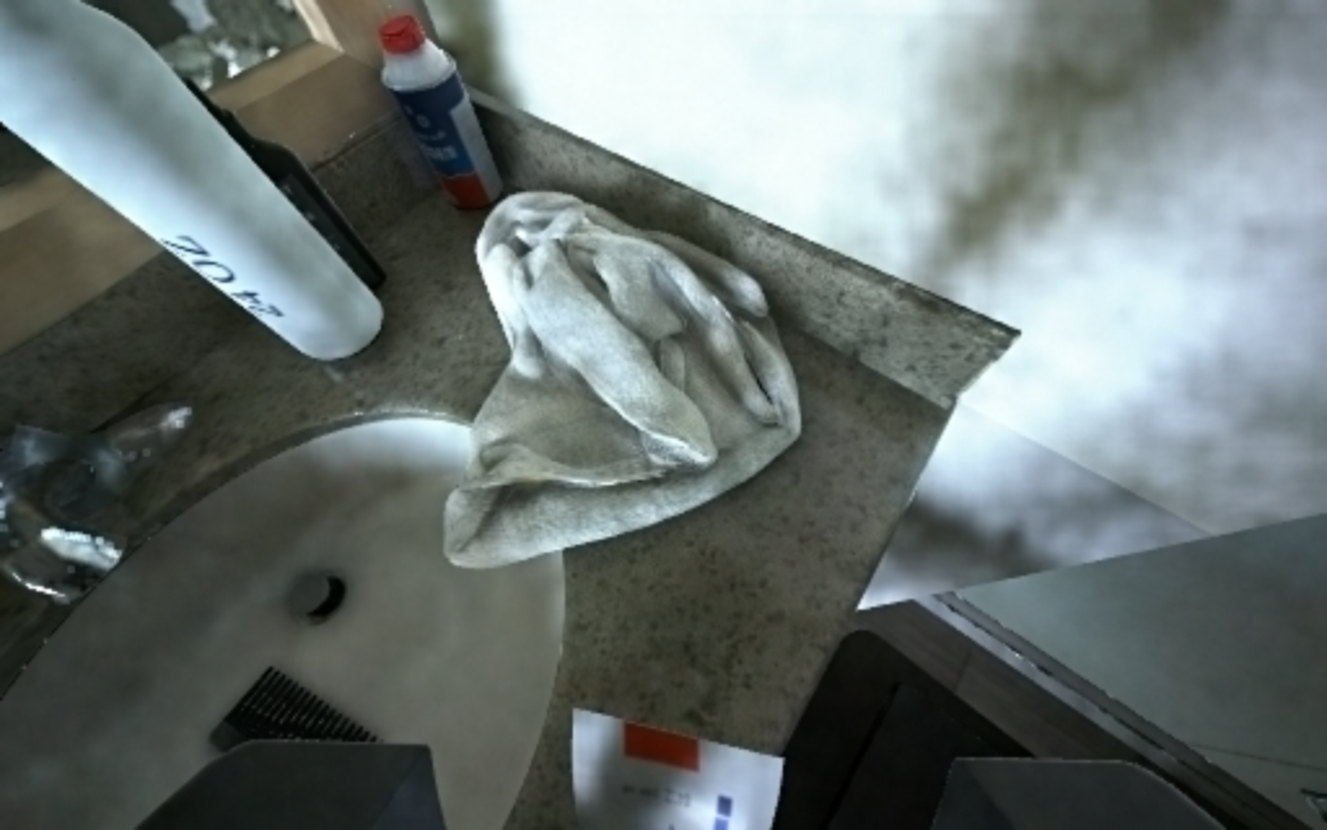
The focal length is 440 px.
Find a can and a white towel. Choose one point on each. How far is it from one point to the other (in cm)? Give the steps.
Can: pixel (470, 180), depth ~ 44.6 cm
White towel: pixel (618, 328), depth ~ 30.6 cm
Offset in the image plane ~ 23.9 cm
Depth offset = 44.6 - 30.6 = 14.0 cm
Distance = sqrt(offset in the image plane**2 + depth offset**2) = sqrt(23.9**2 + 14.0**2) = 27.7 cm
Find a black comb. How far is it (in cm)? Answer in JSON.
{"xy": [231, 732], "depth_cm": 37.6}
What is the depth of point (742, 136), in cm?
30.3
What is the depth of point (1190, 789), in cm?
86.3
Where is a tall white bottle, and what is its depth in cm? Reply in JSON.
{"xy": [94, 71], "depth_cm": 20.3}
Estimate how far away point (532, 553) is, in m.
0.303
